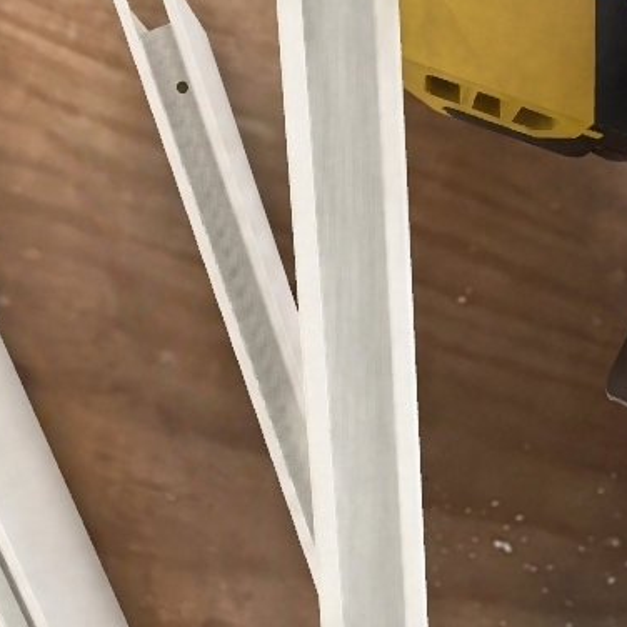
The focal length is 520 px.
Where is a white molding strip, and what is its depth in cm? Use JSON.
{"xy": [371, 406], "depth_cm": 9.7}
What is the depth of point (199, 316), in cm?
21.1
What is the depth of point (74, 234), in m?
0.209
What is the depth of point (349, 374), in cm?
9.7
